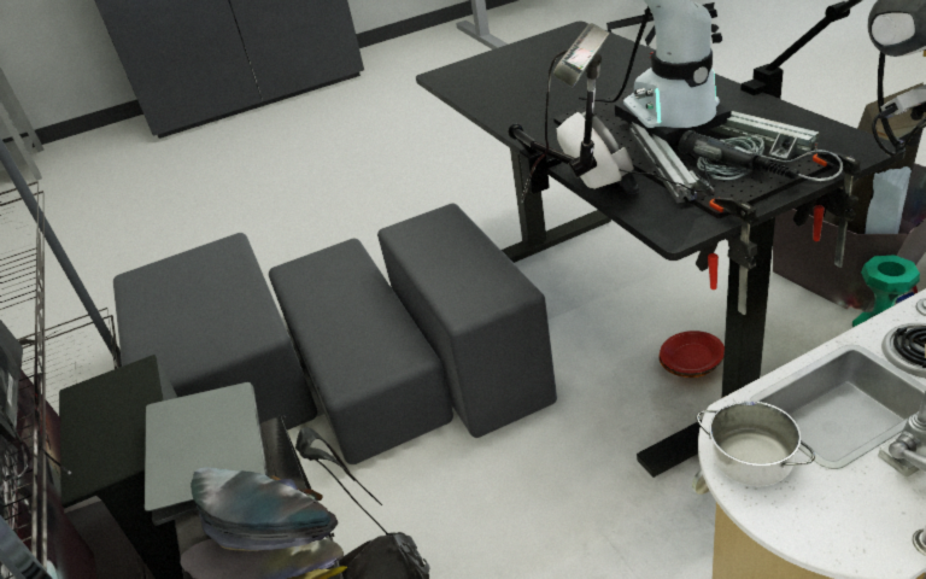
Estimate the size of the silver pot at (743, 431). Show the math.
True size ≈ 13.5 cm
Opposite edges: (731, 403), (778, 481)
Apparent size = √((778 - 731)² + (481 - 403)²) = 91 px
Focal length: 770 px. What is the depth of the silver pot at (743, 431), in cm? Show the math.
Distance from the camera = focal length × true size / apparent size = 770 × 13.5 / 91 = 114.2 cm
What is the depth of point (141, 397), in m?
1.76
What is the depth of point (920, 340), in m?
1.33
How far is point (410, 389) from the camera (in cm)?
200.8
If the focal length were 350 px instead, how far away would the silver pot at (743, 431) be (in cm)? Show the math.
Distance from the camera = focal length × true size / apparent size = 350 × 13.5 / 91 = 51.9 cm
